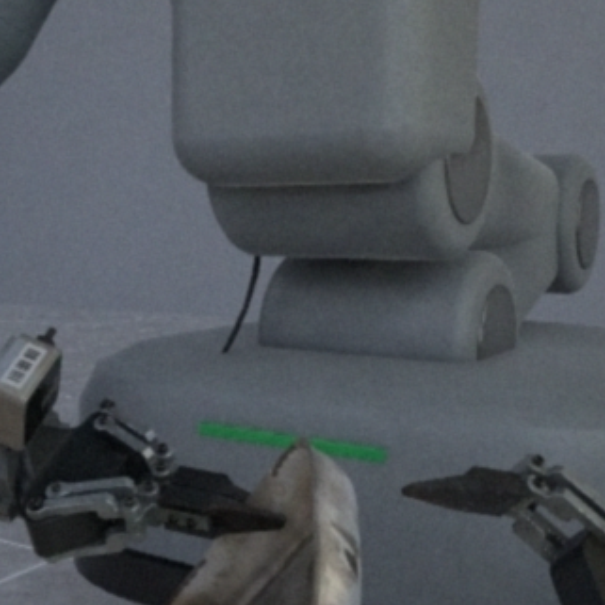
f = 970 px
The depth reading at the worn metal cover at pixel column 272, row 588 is 488 mm.
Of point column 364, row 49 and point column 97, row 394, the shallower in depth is point column 364, row 49.
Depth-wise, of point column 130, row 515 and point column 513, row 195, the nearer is point column 130, row 515.
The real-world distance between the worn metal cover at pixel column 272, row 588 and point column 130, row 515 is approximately 84 mm.
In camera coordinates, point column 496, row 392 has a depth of 714 mm.
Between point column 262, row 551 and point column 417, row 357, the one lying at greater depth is point column 417, row 357.
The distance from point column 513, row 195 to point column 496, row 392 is 270 mm.
